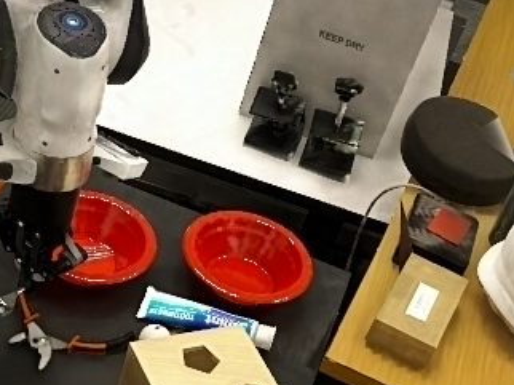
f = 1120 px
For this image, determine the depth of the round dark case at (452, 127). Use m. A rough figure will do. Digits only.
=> 1.7
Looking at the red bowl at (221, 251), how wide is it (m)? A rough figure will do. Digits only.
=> 0.2
